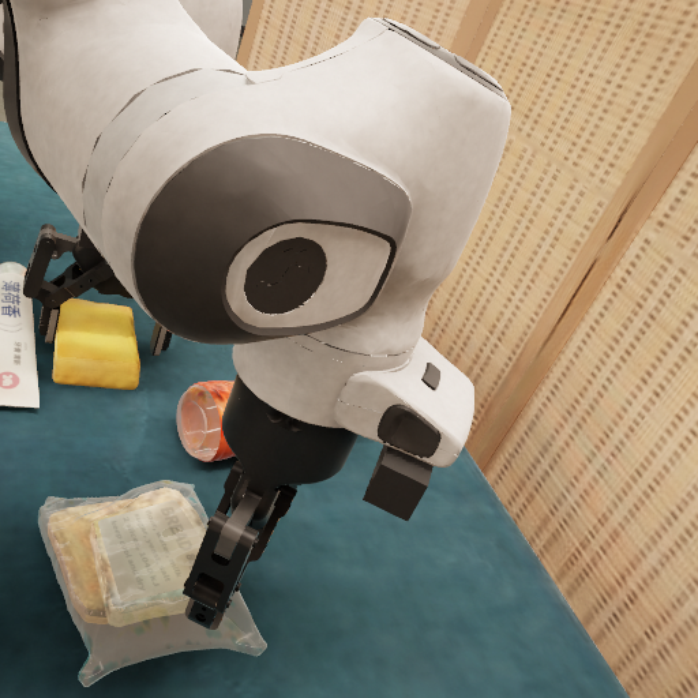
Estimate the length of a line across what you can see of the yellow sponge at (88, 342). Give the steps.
Actual span ~ 7.0 cm
Opposite edges: (54, 340), (137, 347)
Span in the image = sqrt((137 - 54)**2 + (347 - 340)**2) = 83 px
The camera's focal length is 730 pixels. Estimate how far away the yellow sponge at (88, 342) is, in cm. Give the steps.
Depth = focal length * actual span / span in the image = 730 * 7.0 / 83 = 61.6 cm
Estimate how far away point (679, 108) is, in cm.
80.6
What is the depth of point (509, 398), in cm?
100.0
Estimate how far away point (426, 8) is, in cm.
124.7
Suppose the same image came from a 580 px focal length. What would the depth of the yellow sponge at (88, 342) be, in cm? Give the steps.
Depth = focal length * actual span / span in the image = 580 * 7.0 / 83 = 48.9 cm
